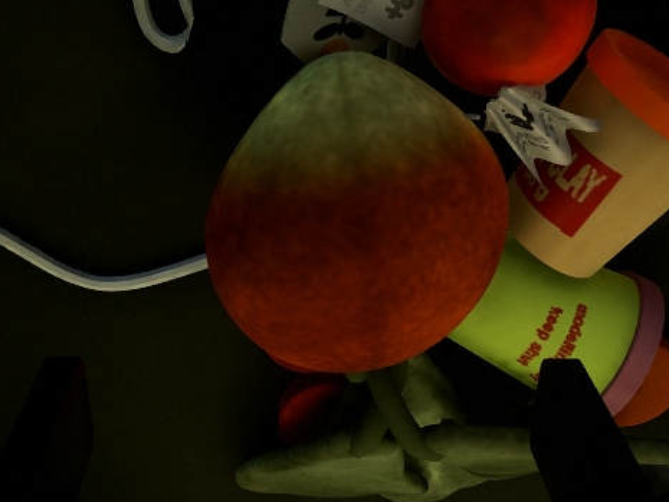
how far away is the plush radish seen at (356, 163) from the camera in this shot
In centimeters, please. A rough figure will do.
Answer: The range from the camera to the plush radish seen at (356, 163) is 20 cm.
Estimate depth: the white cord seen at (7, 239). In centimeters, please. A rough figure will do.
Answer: The camera is separated from the white cord seen at (7, 239) by 28 cm.
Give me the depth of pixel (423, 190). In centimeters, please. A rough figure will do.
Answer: From the lens, pixel (423, 190) is about 20 cm away.
